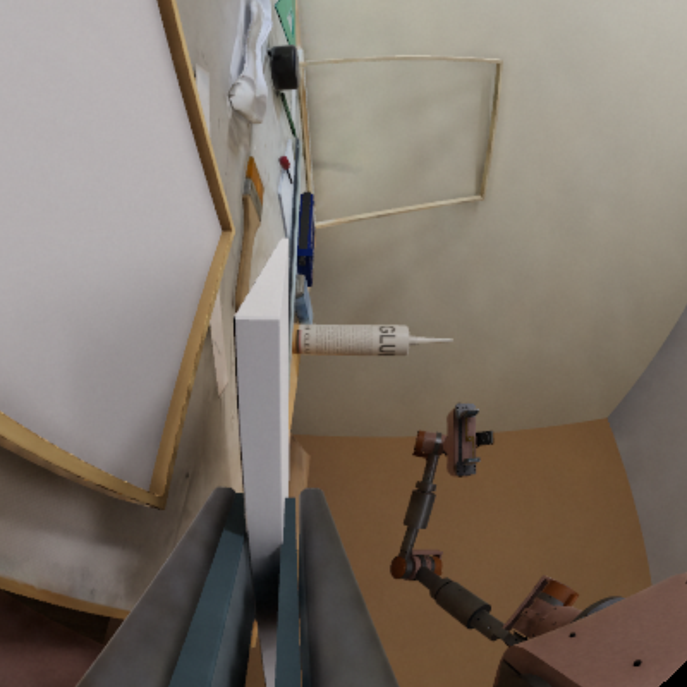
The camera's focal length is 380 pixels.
Measured from the camera, the spot at pixel (248, 236) is 0.345m away.
Measured from the camera, the white crumpled cloth located at (249, 109) is 0.286m away.
Measured from the camera, the black tape measure located at (289, 76) is 0.423m away.
Measured from the camera, the spot at pixel (90, 91) is 0.080m away.
Measured from the camera, the spot at pixel (62, 634) is 0.221m away.
